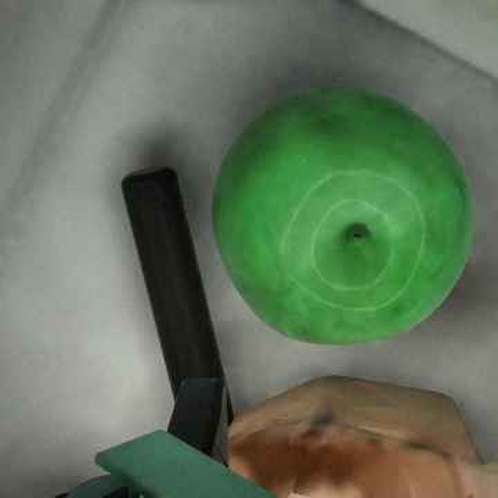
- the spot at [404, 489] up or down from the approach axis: Down
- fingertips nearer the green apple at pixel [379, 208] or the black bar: The green apple
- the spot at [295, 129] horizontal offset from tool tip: 3.0 centimetres left
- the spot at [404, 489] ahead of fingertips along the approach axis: 9.9 centimetres
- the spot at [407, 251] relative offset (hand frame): 0.0 centimetres left, 0.4 centimetres up, 8.6 centimetres forward
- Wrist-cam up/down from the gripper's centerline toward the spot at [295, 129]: Up
